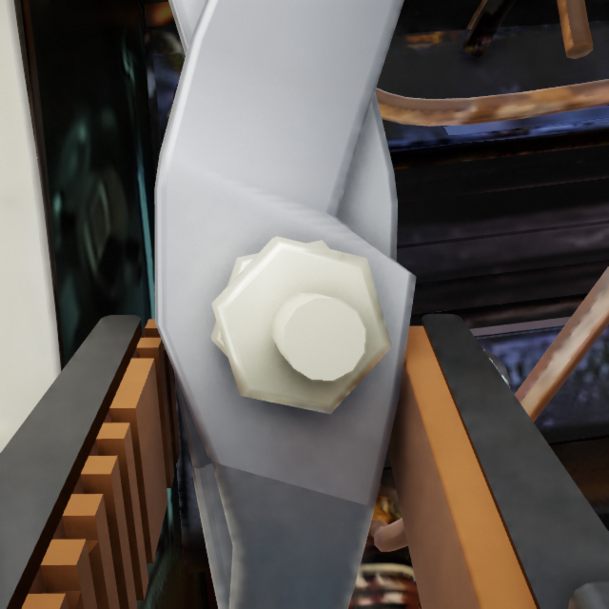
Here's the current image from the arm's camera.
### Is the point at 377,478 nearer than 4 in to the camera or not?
yes

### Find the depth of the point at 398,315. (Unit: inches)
It's about 2.4 in away.

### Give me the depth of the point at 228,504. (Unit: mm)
Close to 60 mm.

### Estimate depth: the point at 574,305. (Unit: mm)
Approximately 237 mm.

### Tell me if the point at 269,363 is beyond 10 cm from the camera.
no

